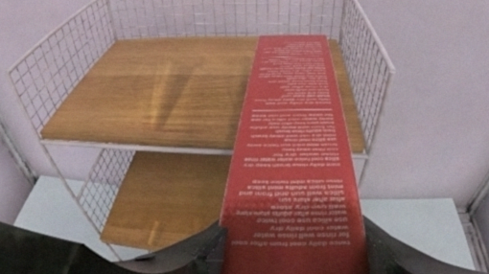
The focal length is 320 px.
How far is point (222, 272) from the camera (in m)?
0.10
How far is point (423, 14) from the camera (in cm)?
42.2
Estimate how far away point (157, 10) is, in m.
0.43
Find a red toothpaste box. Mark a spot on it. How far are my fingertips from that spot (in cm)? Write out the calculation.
Where the fingertips would meet: at (296, 210), depth ≈ 13.9 cm
Red toothpaste box: at (267, 260), depth ≈ 10.1 cm
Ahead = object depth − fingertip depth = 10.1 − 13.9 = -3.8 cm
Right of the fingertips ≈ -1.1 cm
Down from the fingertips ≈ 0.8 cm
Distance = √(ahead² + right² + down²) = √((-3.8)² + (-1.1)² + 0.8²) = 4.0 cm
